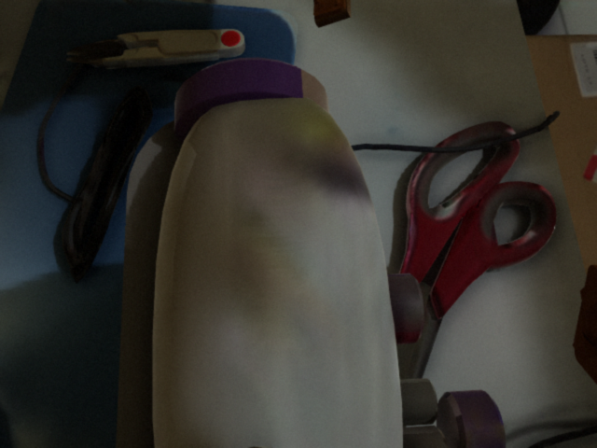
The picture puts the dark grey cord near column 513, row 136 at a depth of 353mm.
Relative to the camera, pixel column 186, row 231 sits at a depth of 141mm.
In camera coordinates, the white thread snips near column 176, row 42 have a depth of 382mm.
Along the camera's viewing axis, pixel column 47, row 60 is 389mm out.
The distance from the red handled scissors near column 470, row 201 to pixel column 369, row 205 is 207mm.
